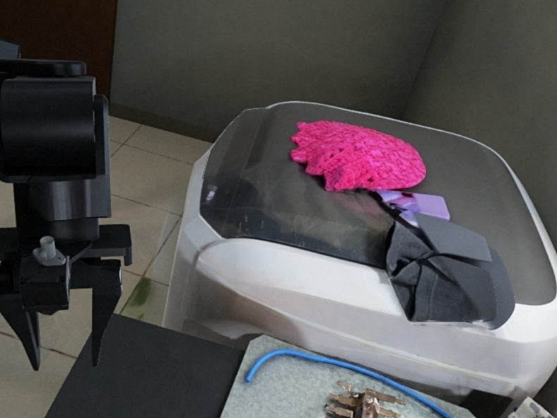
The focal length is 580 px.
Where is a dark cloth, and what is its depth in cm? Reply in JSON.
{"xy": [428, 263], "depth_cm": 73.3}
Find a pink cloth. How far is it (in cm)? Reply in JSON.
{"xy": [360, 150], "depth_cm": 90.8}
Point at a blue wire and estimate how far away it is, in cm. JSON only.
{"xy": [394, 384], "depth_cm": 74.6}
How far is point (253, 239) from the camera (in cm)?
78.3
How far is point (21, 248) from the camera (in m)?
0.38
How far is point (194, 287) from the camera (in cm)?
83.3
